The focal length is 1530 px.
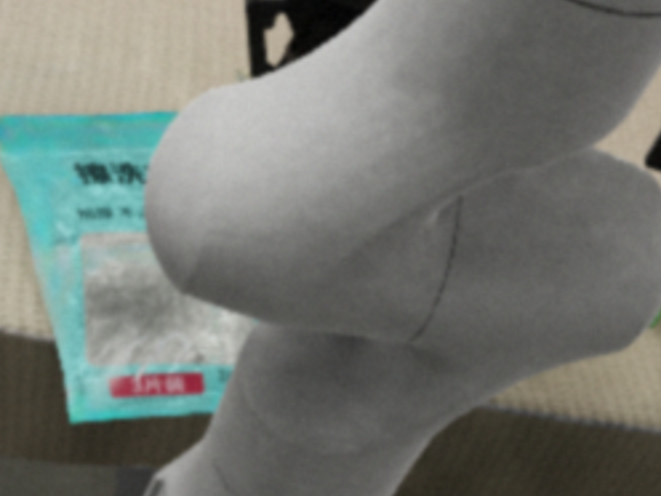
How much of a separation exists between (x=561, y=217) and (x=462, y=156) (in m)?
0.10

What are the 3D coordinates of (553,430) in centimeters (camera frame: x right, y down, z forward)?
(16.7, 13.7, 114.4)

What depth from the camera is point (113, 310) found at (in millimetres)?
1045

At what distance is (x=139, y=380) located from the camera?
3.356ft

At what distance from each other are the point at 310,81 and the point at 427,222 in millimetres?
78

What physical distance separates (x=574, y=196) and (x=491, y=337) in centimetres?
7.5

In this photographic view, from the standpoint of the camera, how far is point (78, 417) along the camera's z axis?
3.278 ft

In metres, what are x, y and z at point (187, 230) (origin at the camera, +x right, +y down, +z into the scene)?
(-0.061, -0.007, 0.660)

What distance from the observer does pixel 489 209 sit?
26.61 inches

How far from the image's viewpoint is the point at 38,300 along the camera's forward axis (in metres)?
1.06

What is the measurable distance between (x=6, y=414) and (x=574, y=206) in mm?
561

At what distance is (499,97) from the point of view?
22.96 inches

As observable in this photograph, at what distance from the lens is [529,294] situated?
68.6cm

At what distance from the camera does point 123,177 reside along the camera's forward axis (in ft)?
3.73

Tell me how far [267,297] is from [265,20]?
1.431 feet

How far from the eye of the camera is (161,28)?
1274 mm

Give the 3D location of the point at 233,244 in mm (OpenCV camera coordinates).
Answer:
(-41, -2, 657)

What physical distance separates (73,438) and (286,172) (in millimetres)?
549
